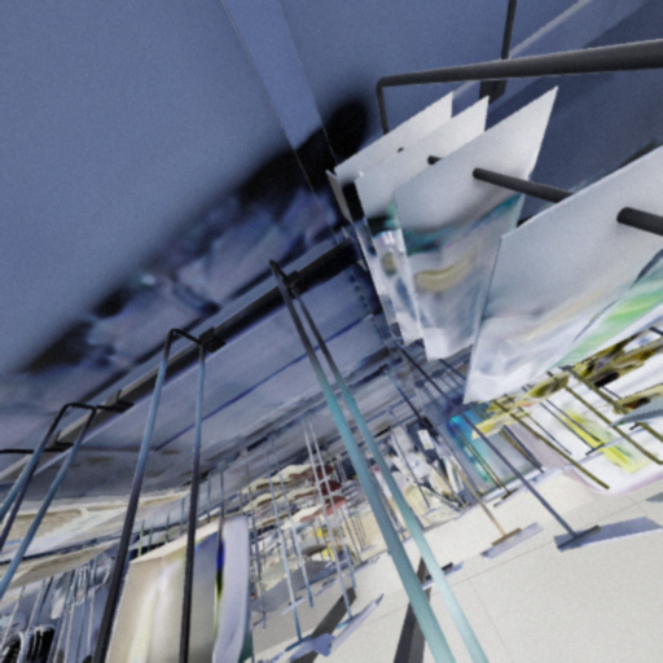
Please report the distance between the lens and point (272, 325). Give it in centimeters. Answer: It's about 34.3 cm away.
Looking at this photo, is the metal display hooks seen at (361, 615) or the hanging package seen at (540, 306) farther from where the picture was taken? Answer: The metal display hooks is the more distant one.
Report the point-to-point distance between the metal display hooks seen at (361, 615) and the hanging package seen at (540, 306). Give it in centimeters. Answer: Just about 44.1 cm.
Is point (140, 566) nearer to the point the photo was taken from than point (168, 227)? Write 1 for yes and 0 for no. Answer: 0
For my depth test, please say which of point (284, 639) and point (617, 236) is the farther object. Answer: It's point (284, 639).
